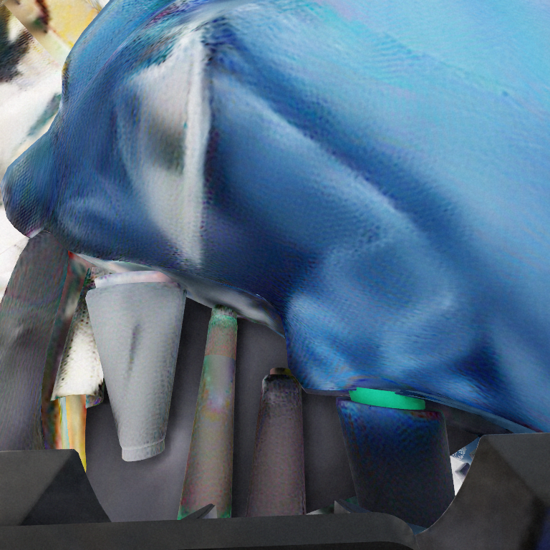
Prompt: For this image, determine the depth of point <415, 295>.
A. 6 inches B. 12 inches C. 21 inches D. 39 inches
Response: A. 6 inches

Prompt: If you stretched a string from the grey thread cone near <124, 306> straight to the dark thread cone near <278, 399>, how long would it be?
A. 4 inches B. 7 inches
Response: A. 4 inches

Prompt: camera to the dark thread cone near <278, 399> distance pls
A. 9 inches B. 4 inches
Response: A. 9 inches

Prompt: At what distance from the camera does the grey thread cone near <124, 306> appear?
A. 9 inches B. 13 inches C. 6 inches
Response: A. 9 inches

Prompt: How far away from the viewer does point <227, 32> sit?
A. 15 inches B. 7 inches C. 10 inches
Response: B. 7 inches

